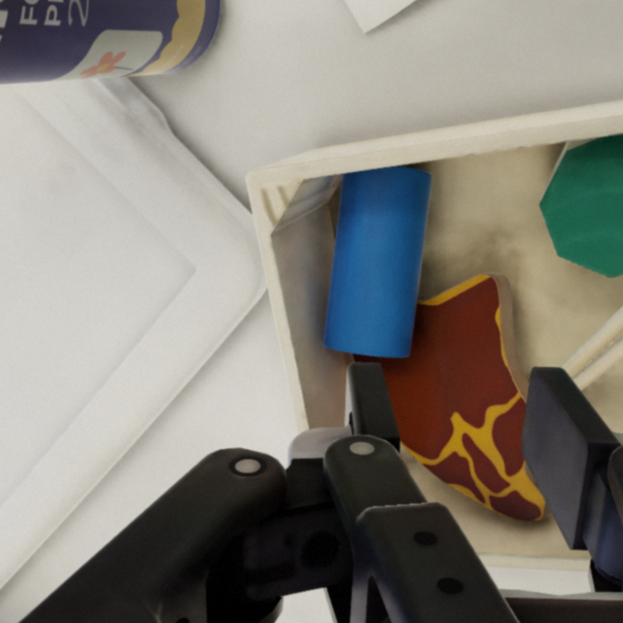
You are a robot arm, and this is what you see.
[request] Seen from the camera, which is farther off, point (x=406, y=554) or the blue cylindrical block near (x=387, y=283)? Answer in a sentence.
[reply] Of point (x=406, y=554) and the blue cylindrical block near (x=387, y=283), the camera is farther from the blue cylindrical block near (x=387, y=283).
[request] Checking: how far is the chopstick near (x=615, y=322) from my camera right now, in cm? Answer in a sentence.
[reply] From the viewpoint of this photo, the chopstick near (x=615, y=322) is 21.9 cm away.
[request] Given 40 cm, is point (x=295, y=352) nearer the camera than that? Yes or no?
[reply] yes
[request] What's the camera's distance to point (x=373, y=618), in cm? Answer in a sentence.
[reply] Relative to the camera, point (x=373, y=618) sits at a depth of 10.0 cm.
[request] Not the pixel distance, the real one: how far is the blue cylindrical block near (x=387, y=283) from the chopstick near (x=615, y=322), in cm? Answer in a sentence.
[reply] From the blue cylindrical block near (x=387, y=283) to the chopstick near (x=615, y=322) it is 6.9 cm.
